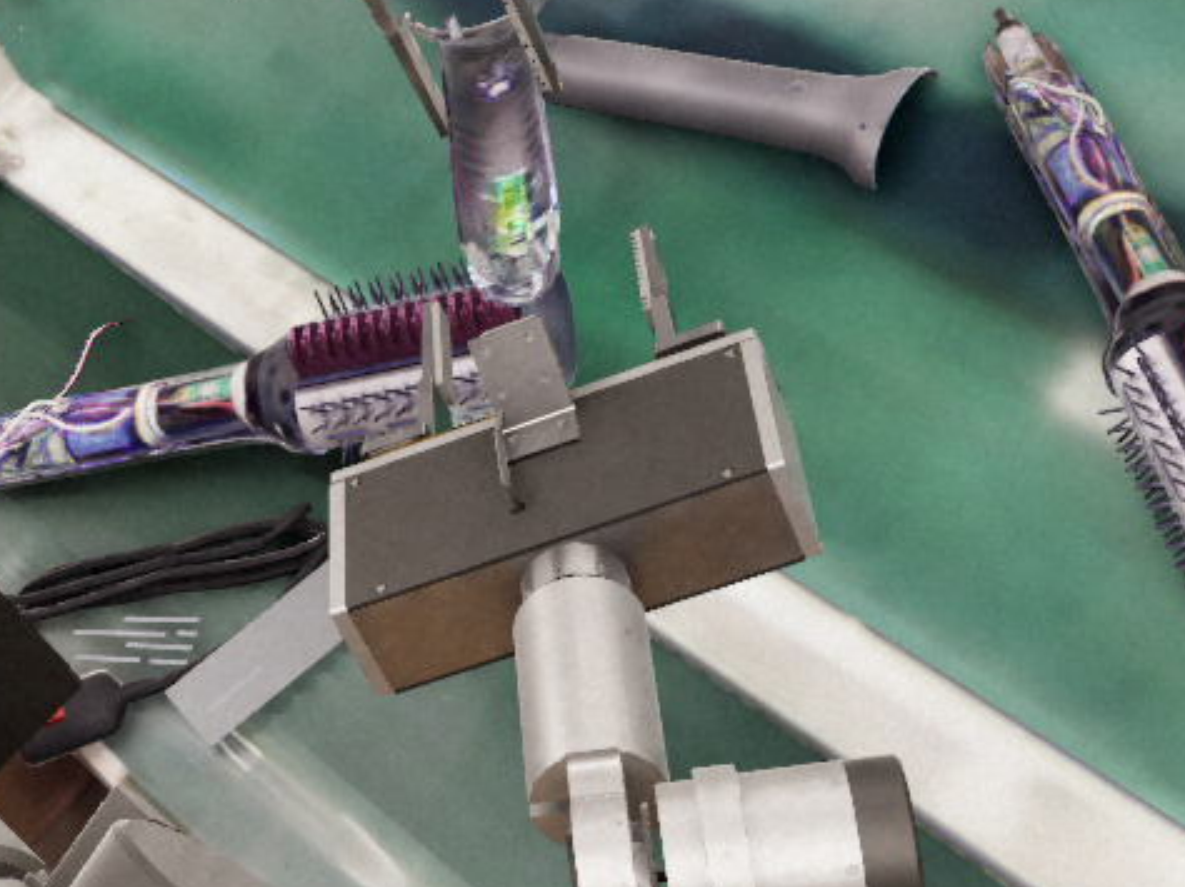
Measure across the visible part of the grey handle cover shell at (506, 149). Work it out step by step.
Real size ≈ 4.3 cm
Endpoints: (450, 163), (549, 139)
Size in pixels = sqrt((549 - 450)^2 + (163 - 139)^2) = 102 px
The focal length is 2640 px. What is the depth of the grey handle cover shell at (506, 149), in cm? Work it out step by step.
Distance from the camera = focal length * real size / size in pixels = 2640 * 4.3 / 102 = 111.3 cm
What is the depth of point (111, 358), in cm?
139.5
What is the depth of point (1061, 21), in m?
1.293
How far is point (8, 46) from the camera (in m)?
1.603
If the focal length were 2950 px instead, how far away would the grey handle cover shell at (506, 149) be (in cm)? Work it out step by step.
Distance from the camera = focal length * real size / size in pixels = 2950 * 4.3 / 102 = 124.4 cm
